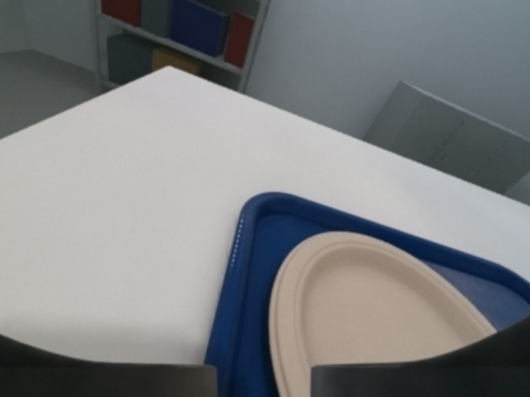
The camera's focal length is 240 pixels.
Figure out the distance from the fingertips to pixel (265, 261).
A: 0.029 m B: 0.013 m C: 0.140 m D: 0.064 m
C
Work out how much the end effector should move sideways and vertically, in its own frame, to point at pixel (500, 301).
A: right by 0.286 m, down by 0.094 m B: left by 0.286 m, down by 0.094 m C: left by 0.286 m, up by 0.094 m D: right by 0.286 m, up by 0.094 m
A
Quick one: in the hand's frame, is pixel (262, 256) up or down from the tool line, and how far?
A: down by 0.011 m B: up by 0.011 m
A
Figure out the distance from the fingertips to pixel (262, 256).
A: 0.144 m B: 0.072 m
A
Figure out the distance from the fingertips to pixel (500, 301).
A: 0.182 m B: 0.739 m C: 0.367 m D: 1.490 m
C
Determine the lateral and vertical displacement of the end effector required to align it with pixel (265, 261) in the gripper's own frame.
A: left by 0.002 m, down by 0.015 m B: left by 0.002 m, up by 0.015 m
A
